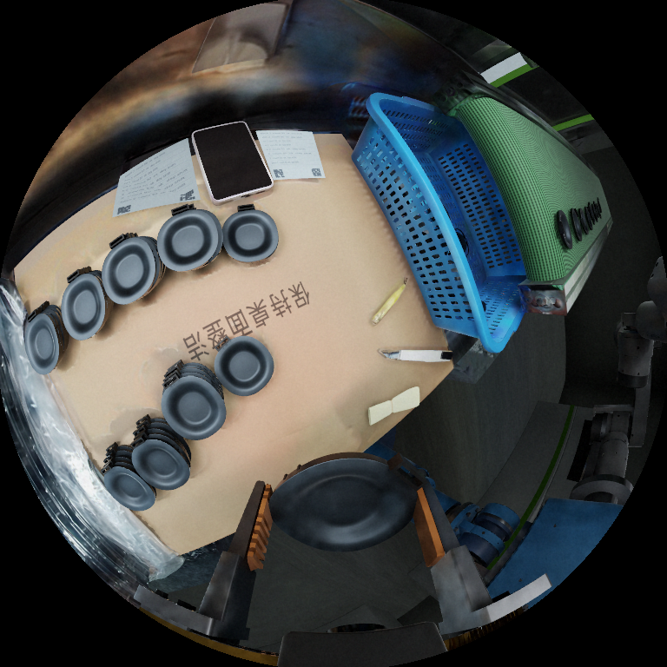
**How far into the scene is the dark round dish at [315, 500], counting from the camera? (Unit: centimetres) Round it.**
Approximately 8 cm.

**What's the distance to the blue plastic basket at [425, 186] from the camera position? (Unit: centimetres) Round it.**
Its depth is about 20 cm.

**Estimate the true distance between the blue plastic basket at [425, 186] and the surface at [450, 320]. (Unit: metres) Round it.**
Close to 0.19 m.

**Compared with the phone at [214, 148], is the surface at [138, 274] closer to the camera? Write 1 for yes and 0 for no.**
1

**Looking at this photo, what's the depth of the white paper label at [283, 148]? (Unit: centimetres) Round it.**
Somewhere near 25 cm.

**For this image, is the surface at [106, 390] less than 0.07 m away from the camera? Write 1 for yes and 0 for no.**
0

